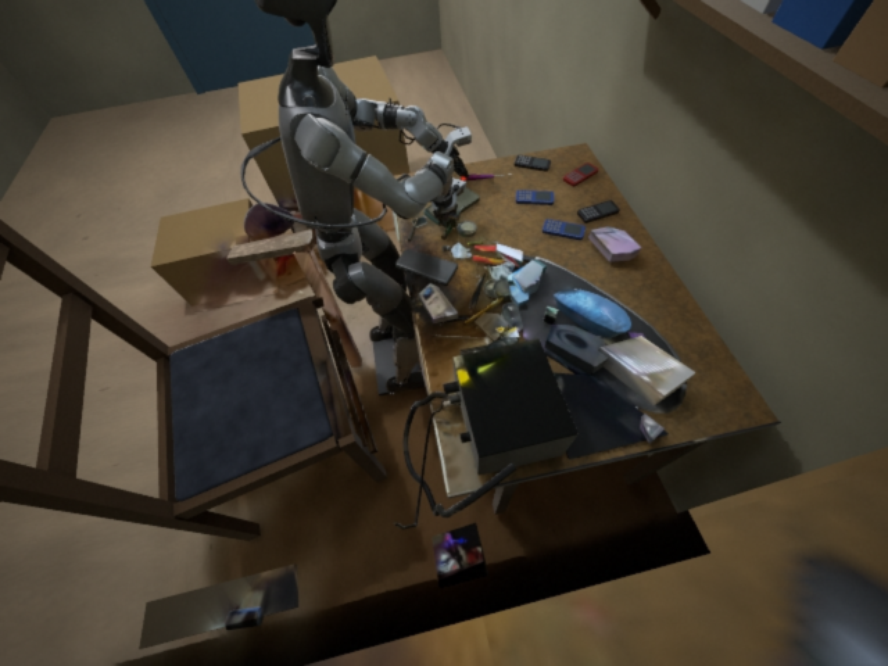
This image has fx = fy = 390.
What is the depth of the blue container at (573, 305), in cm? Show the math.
True size ~ 17.3 cm
Edge pixels: (557, 291), (626, 331)
Apparent size = sqrt((626 - 557)**2 + (331 - 291)**2) = 80 px
Depth = focal length * true size / apparent size = 390 * 17.3 / 80 = 84.3 cm
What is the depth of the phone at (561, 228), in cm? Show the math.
True size ~ 10.9 cm
Edge pixels: (544, 225), (583, 233)
Apparent size = sqrt((583 - 544)**2 + (233 - 225)**2) = 40 px
Depth = focal length * true size / apparent size = 390 * 10.9 / 40 = 106.3 cm
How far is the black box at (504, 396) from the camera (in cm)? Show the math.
True size ~ 22.2 cm
Edge pixels: (493, 348), (521, 464)
Apparent size = sqrt((521 - 493)**2 + (464 - 348)**2) = 119 px
Depth = focal length * true size / apparent size = 390 * 22.2 / 119 = 72.8 cm
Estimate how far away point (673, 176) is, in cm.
98.2
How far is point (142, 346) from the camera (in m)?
1.15
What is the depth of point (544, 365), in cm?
71.8
